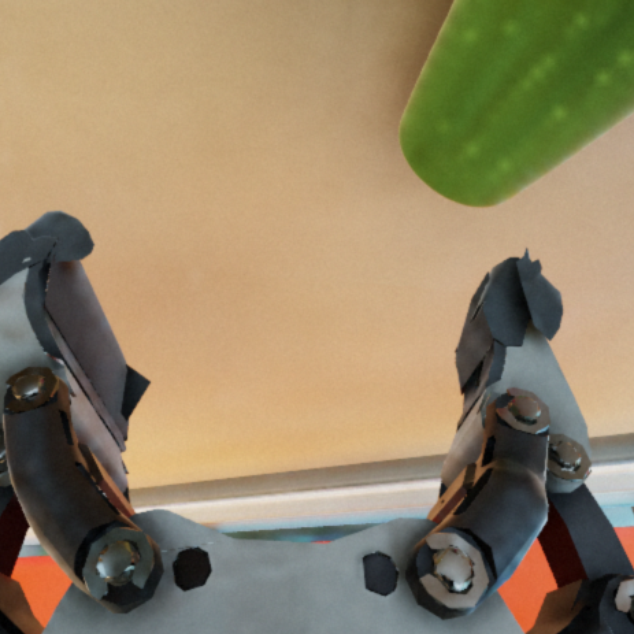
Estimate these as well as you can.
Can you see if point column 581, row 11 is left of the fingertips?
no
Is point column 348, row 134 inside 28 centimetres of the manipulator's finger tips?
yes
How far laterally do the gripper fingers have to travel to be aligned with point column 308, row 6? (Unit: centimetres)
right by 0.6 centimetres
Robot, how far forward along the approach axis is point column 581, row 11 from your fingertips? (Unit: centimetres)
about 3.3 centimetres
